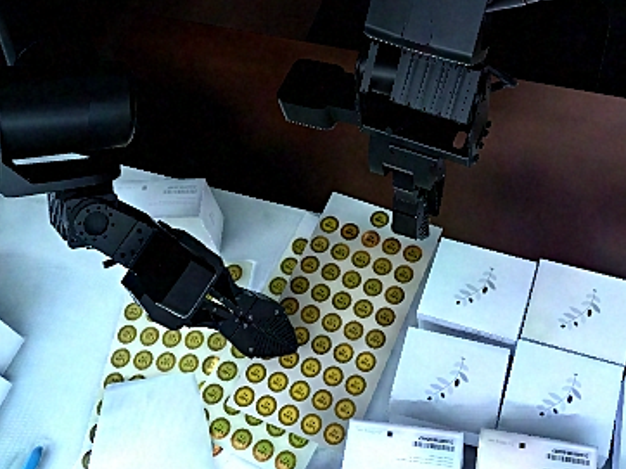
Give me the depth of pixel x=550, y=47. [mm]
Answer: approx. 1598 millimeters
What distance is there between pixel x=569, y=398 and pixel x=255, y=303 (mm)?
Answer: approx. 314 millimeters
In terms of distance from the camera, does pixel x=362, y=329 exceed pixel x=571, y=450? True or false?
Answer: true
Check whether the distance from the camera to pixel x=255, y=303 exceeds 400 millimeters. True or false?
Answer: true
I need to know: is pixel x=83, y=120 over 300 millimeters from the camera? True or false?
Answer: true
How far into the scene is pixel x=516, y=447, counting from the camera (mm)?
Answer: approx. 752 millimeters
